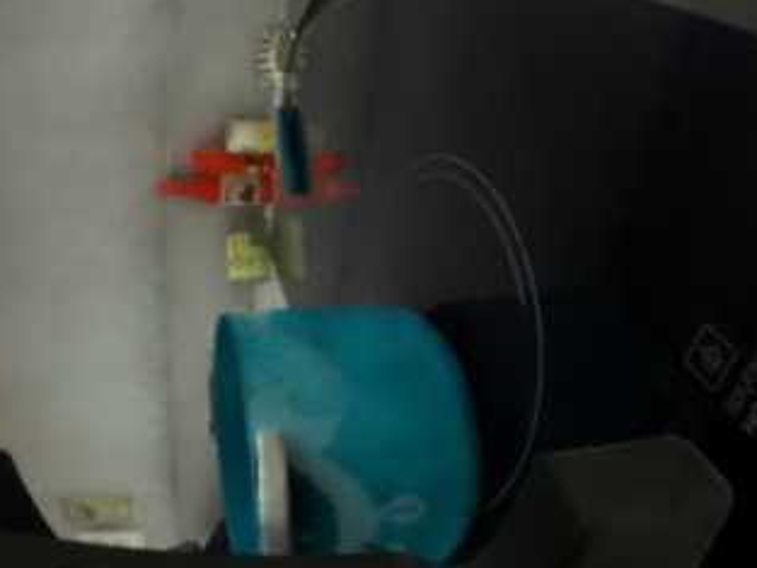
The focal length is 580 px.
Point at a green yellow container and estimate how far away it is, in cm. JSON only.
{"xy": [240, 267], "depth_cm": 54.0}
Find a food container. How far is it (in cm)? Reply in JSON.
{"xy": [245, 141], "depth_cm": 50.3}
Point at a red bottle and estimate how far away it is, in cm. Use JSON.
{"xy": [240, 165], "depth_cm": 52.4}
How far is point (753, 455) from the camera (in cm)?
8.4
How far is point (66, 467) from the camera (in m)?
0.733
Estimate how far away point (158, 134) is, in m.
0.540
